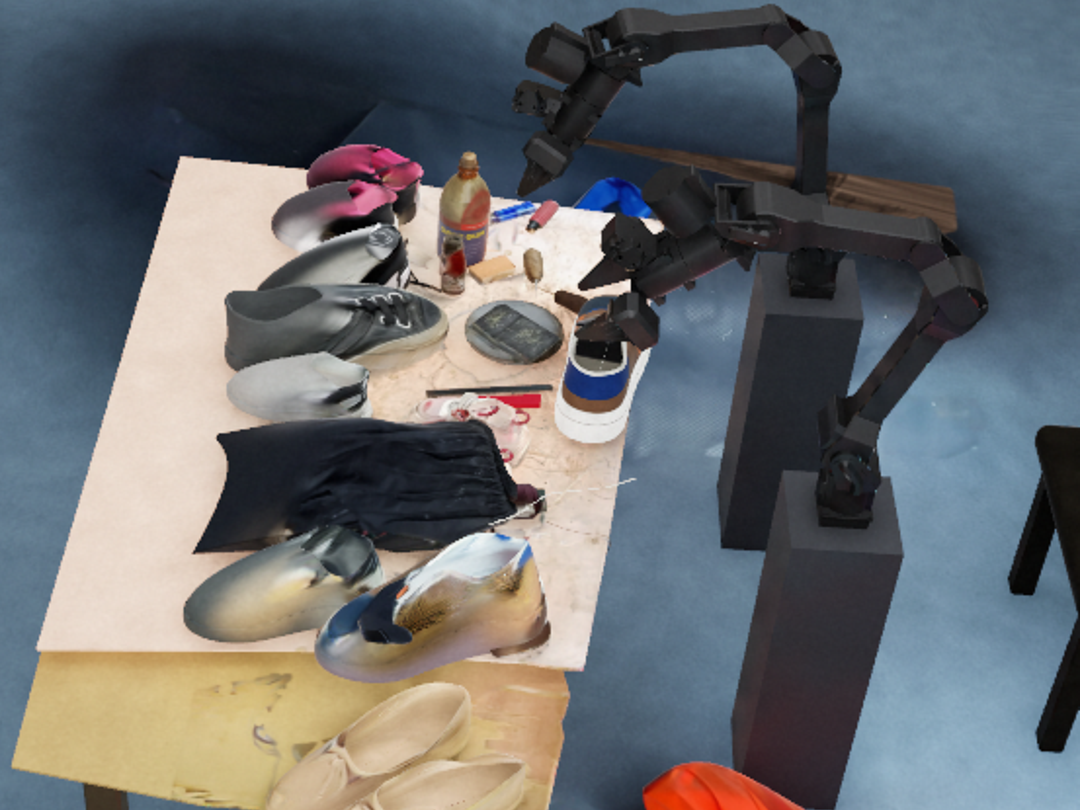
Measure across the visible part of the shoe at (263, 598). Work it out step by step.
Real size ≈ 23.6 cm
Opposite edges: (187, 629), (377, 554)
Size in the image = √((377 - 187)² + (629 - 554)²) = 204 px
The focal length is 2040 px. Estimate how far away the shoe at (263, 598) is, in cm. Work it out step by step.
Distance from the camera = focal length × real size / size in the image = 2040 × 23.6 / 204 = 236.0 cm
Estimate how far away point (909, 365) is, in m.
2.394
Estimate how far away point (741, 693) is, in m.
2.877
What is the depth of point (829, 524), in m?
2.556
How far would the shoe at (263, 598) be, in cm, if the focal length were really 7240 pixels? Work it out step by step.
Distance from the camera = focal length × real size / size in the image = 7240 × 23.6 / 204 = 837.6 cm
